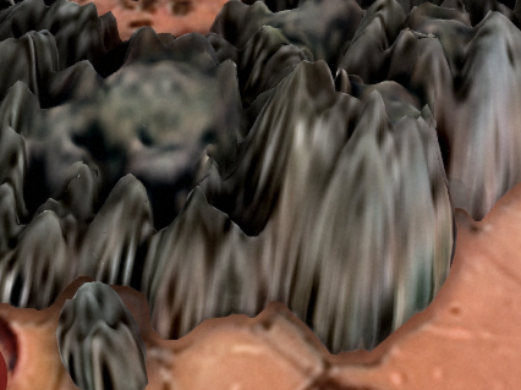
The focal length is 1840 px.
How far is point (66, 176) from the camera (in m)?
0.36
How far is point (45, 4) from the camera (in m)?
0.39
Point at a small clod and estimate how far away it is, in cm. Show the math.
Position in the image: (86, 325)
Edges: (66, 369), (139, 327)
Size in the image = sqrt((139 - 66)^2 + (369 - 327)^2) = 84 px
Physical size ≈ 1.6 cm
Depth = focal length * physical size / size in the image = 1840 * 1.6 / 84 = 35.0 cm
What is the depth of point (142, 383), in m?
0.34
